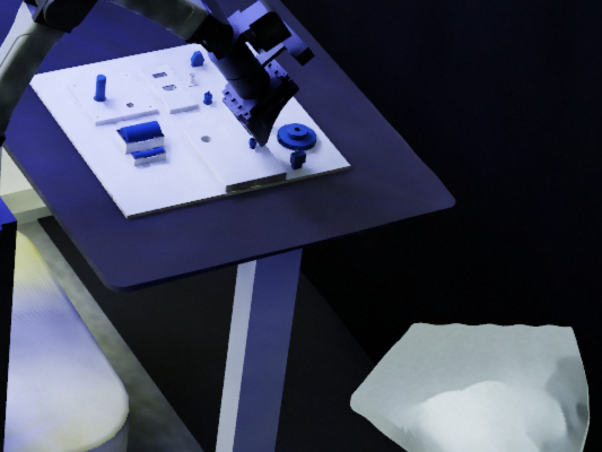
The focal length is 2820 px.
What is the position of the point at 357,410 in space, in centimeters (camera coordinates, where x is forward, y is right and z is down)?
(430.4, 8.6, 28.2)

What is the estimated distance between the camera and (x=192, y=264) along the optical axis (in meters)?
4.168

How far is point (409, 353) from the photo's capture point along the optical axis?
4.366 metres

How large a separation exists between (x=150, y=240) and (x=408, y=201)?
16.52 inches

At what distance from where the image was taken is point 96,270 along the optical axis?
13.655 feet

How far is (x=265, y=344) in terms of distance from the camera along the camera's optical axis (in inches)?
172.97

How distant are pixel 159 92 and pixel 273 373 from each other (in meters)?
0.482

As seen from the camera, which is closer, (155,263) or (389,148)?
(155,263)

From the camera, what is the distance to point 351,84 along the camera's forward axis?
4.587 meters

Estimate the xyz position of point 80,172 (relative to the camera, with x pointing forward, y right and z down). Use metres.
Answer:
(4.319, -0.337, -0.082)

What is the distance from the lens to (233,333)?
440.3cm

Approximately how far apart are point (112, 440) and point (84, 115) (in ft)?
1.777

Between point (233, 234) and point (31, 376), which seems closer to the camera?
point (233, 234)

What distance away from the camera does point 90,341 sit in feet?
15.578

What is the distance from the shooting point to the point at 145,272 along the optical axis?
414.2 centimetres

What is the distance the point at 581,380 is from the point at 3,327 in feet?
2.934

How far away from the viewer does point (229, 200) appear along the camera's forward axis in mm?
4303

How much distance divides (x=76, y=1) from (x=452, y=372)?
2.748 ft

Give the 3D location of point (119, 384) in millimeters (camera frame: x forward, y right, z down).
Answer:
(4670, -301, 262)

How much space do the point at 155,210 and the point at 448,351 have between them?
0.512 m

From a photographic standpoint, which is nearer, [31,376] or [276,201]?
[276,201]
